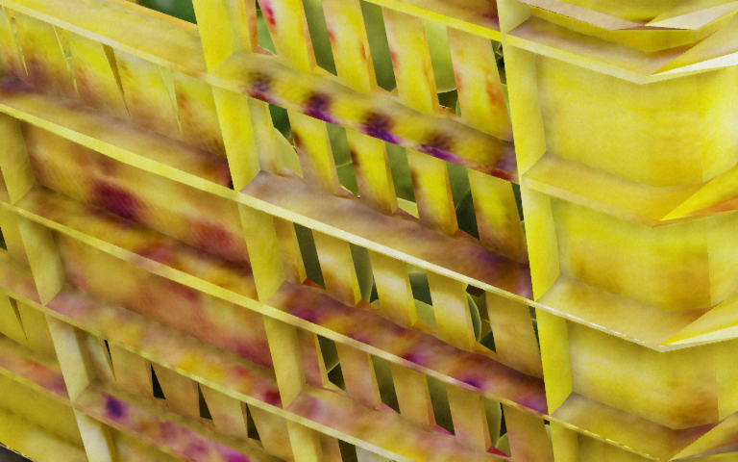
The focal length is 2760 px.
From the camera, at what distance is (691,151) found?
0.578 m

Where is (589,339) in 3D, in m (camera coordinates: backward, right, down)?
(-0.633, 0.051, 0.025)

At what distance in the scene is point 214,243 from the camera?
696 millimetres

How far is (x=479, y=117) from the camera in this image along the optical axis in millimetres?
603

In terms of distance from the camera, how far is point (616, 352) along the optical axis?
63.1 centimetres

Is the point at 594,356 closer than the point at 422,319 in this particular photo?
Yes

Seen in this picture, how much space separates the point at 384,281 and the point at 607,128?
10.2 centimetres

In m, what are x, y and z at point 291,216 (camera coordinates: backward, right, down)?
(-0.651, -0.018, -0.004)

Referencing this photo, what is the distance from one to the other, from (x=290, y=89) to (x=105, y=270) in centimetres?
13.2

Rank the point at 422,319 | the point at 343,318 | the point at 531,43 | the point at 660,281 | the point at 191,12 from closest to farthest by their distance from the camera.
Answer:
the point at 531,43, the point at 660,281, the point at 343,318, the point at 422,319, the point at 191,12

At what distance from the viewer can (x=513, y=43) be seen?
568 mm

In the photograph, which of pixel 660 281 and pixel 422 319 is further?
pixel 422 319

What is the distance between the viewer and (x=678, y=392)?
62.9cm

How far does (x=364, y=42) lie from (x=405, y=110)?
0.018 metres

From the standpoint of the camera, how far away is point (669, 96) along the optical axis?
0.568 metres

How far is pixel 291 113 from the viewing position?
641 mm

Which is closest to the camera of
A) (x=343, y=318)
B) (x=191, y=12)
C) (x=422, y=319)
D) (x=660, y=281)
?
(x=660, y=281)

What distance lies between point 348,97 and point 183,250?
0.099 meters

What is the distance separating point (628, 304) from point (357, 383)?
109 mm

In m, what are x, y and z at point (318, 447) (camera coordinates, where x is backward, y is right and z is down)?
(-0.731, -0.013, 0.057)

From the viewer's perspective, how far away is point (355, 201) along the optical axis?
25.61 inches

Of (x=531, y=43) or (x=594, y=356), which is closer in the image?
(x=531, y=43)

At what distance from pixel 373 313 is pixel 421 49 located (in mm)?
99
